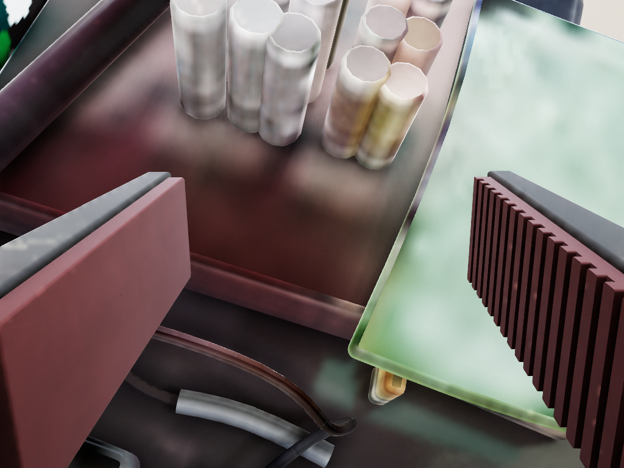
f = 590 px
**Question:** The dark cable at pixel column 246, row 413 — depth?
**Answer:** 196 millimeters or so.

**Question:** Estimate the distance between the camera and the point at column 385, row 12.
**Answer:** Around 181 millimeters.

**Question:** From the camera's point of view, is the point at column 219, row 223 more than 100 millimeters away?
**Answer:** Yes.

